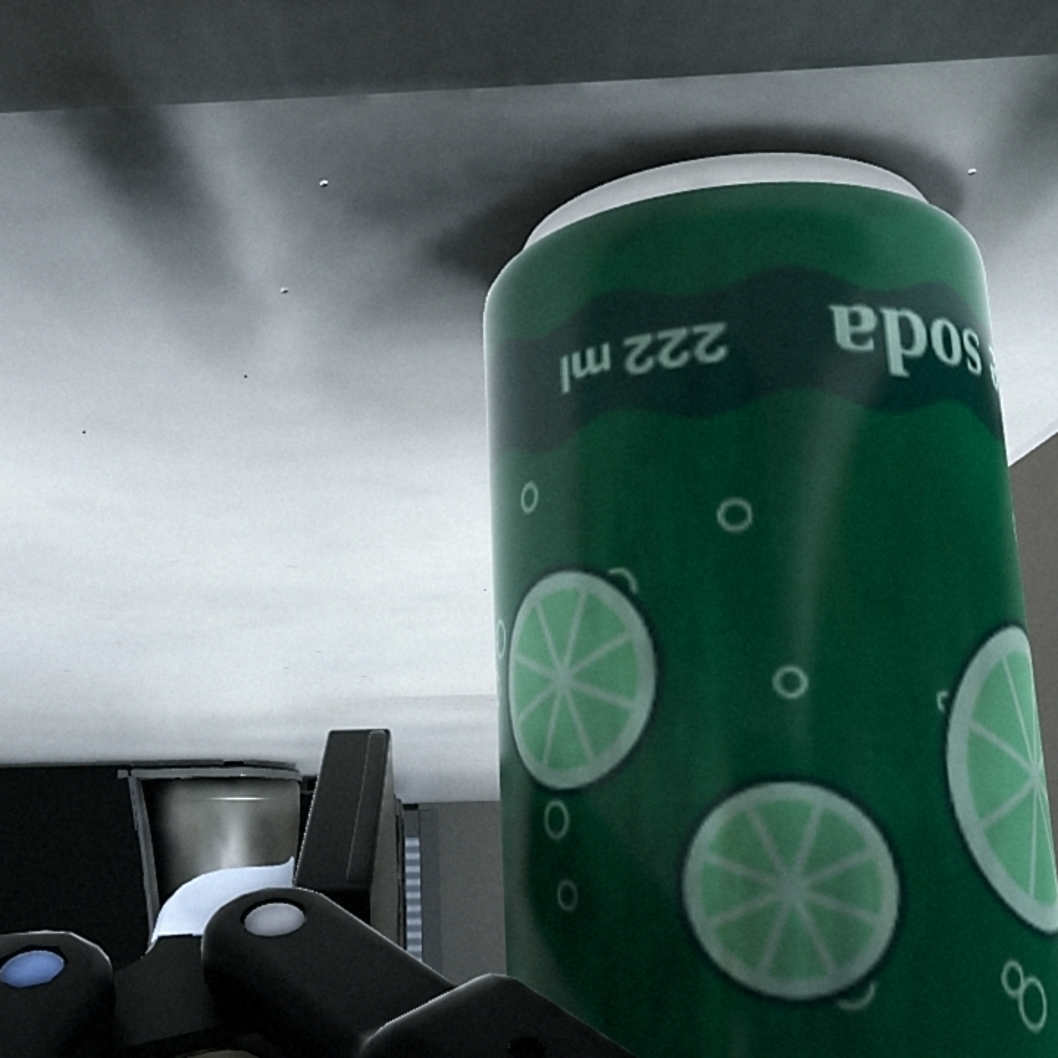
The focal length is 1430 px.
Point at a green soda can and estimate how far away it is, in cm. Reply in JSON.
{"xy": [707, 670], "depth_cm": 13.6}
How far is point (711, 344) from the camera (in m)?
0.14
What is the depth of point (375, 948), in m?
0.11
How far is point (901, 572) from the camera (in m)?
0.14
